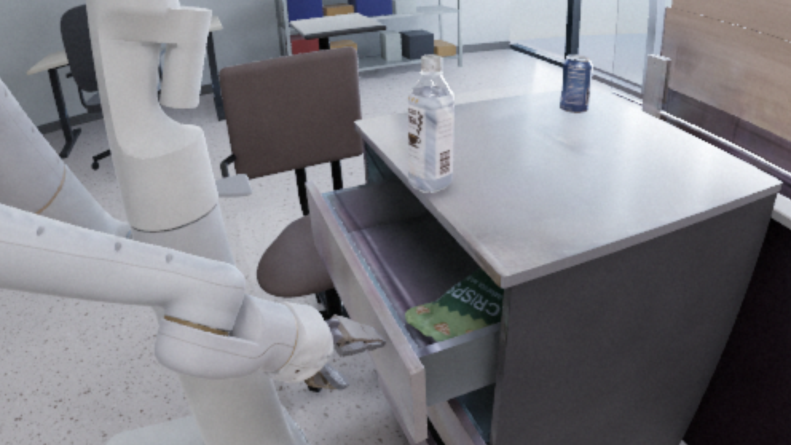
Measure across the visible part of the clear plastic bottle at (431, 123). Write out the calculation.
Real size ≈ 18.1 cm
Edges: (431, 71), (431, 192)
Size in the image = 192 - 71 = 121 px
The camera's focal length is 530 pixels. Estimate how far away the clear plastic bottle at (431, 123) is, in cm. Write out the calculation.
Distance = focal length × real size / size in the image = 530 × 18.1 / 121 = 79.3 cm
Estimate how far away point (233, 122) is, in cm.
146.0
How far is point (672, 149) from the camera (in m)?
0.95
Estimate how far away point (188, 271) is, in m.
0.48
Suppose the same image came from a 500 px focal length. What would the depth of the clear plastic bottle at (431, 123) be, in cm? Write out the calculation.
Distance = focal length × real size / size in the image = 500 × 18.1 / 121 = 74.8 cm
